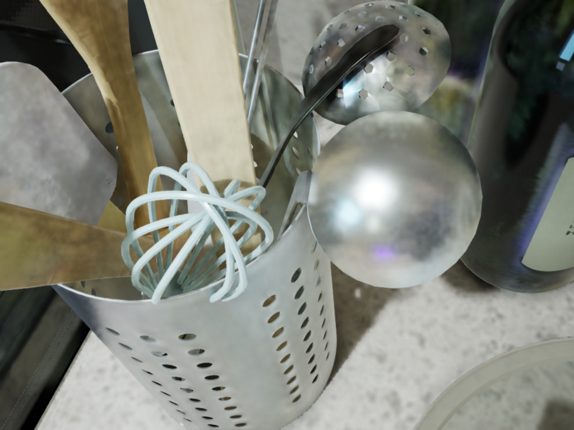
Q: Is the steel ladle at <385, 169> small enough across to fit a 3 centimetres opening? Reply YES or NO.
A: NO.
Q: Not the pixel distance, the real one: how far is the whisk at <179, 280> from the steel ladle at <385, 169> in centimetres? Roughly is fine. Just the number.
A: 11
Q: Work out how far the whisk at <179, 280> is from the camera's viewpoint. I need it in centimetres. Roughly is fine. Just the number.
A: 27
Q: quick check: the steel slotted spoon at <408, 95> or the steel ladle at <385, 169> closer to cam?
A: steel ladle
